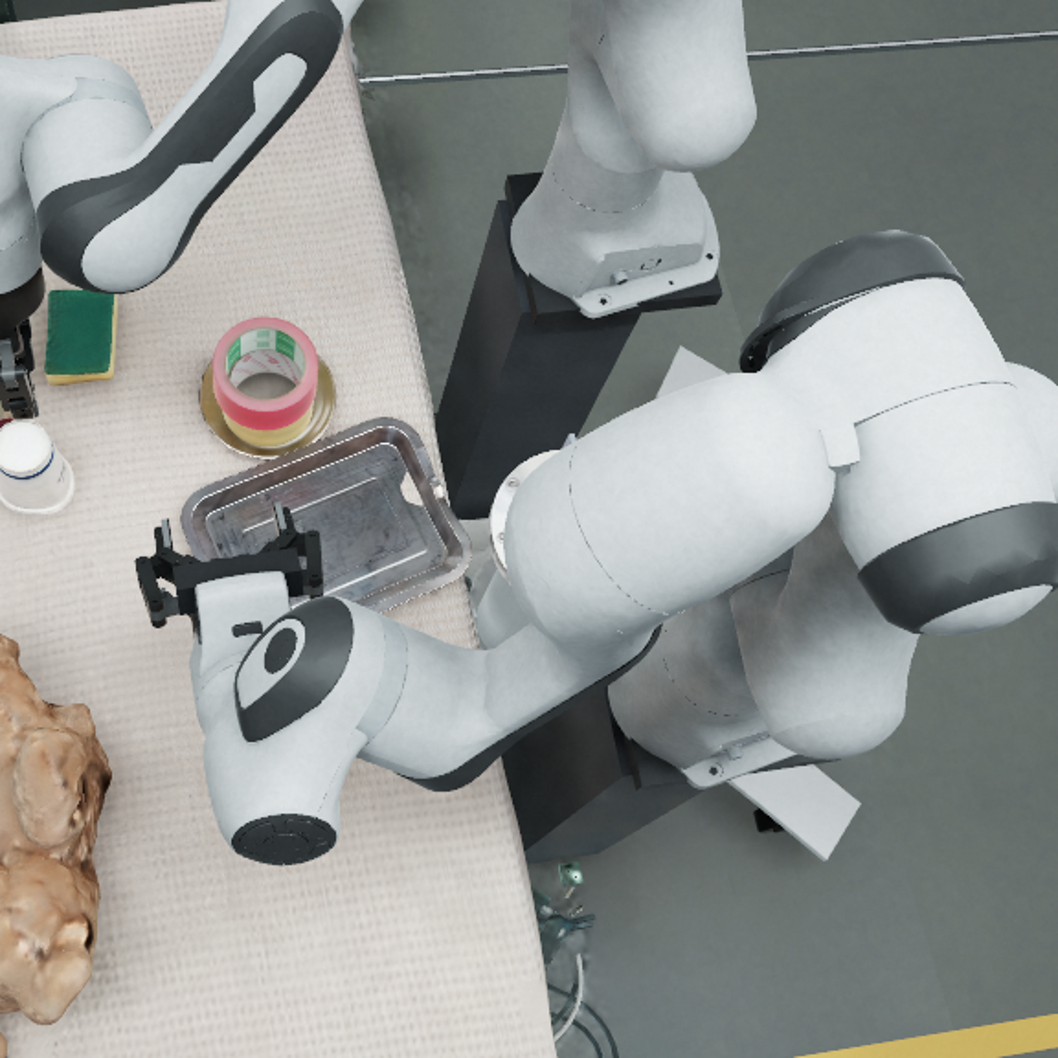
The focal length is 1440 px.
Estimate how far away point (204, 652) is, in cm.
101.4
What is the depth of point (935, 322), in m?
0.73
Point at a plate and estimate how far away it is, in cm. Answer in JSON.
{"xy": [215, 414], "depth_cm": 146.4}
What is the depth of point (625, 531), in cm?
73.5
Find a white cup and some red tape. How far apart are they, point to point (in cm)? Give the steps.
White cup: at (19, 452), depth: about 134.7 cm
Red tape: at (247, 333), depth: about 139.4 cm
Offset across the image: about 24.0 cm
Depth offset = 139.4 - 134.7 = 4.7 cm
Distance = sqrt(offset across the image^2 + depth offset^2) = sqrt(24.0^2 + 4.7^2) = 24.5 cm
